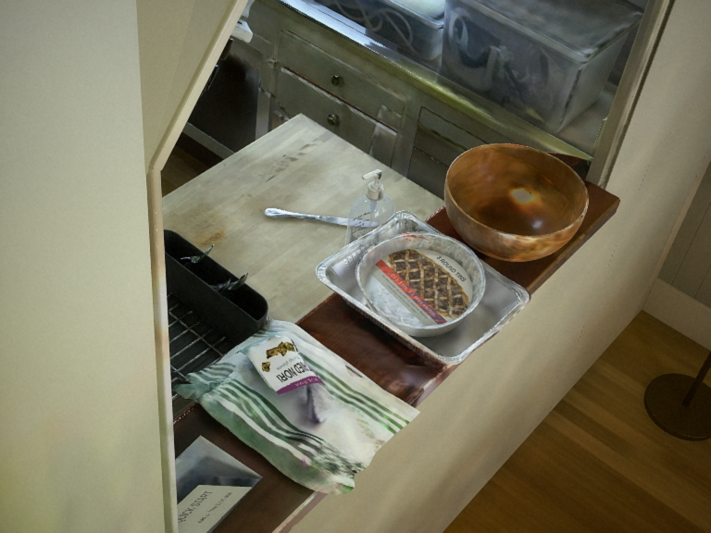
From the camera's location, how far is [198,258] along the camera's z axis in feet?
6.226

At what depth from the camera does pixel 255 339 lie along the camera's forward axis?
178.7cm

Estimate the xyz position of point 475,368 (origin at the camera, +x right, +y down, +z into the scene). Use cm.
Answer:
(25.0, 21.3, 212.3)

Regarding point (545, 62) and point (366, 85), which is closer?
point (545, 62)

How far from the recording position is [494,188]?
2.057m

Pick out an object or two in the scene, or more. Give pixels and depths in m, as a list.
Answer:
- round foil pan (401,296): 1.838 m
- large wooden bowl (523,209): 2.049 m
- kitchen drawer (385,102): 2.817 m

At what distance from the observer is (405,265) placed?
1888 mm

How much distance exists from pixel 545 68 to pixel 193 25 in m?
1.711

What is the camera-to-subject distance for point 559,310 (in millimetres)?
2460

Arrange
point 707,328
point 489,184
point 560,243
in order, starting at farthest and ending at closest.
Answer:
point 707,328, point 489,184, point 560,243

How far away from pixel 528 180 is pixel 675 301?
4.852 feet

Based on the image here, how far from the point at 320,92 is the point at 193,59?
6.974 feet

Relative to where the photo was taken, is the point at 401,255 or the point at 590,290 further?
the point at 590,290

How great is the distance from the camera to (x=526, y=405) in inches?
108.32

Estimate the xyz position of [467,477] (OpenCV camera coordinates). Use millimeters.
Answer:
(289, 548, 2637)

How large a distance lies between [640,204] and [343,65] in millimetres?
905

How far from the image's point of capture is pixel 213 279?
1.917m

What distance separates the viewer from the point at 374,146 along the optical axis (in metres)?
2.945
